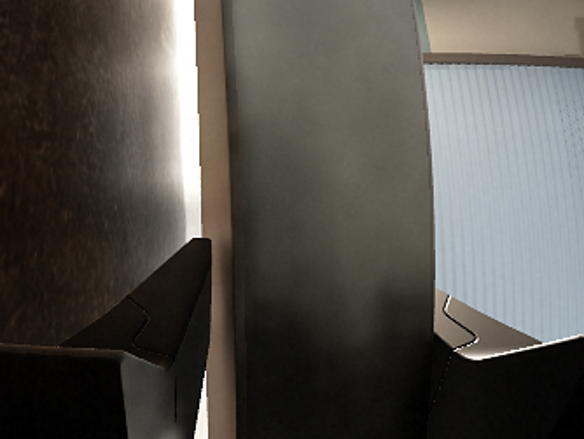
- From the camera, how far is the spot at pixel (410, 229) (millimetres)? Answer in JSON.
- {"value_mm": 65}
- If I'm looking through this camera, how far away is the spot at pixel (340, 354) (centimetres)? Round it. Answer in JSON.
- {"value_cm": 6}
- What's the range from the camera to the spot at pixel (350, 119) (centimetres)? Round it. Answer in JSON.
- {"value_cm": 6}
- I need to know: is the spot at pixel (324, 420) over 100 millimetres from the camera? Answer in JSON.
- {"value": false}
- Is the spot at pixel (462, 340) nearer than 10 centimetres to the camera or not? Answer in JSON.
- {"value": true}
